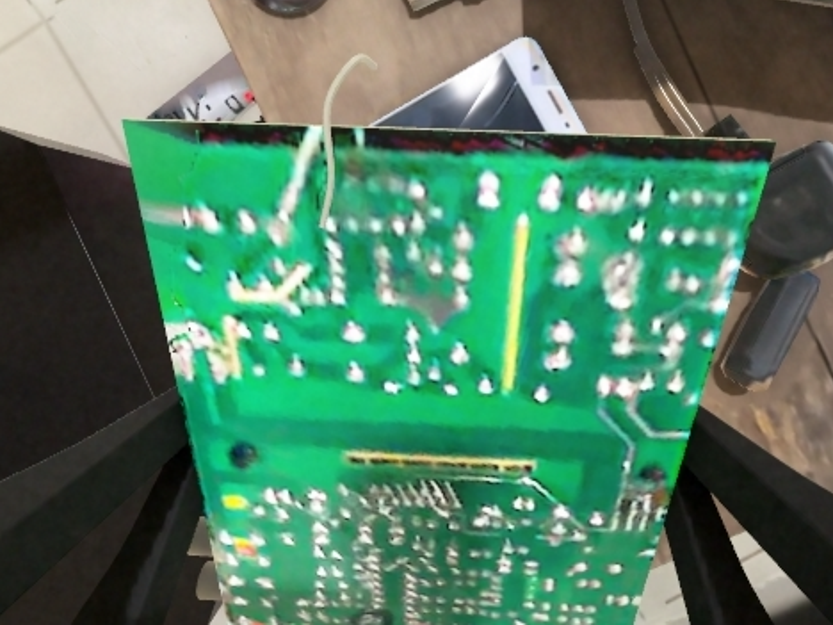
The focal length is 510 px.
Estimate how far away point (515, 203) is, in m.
0.08
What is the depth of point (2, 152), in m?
0.53
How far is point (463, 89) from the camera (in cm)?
23.7
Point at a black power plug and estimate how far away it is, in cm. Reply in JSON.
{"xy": [810, 202], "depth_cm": 21.6}
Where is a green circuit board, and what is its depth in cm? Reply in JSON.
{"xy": [365, 365], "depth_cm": 8.8}
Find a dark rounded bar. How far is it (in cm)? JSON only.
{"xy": [753, 360], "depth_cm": 22.4}
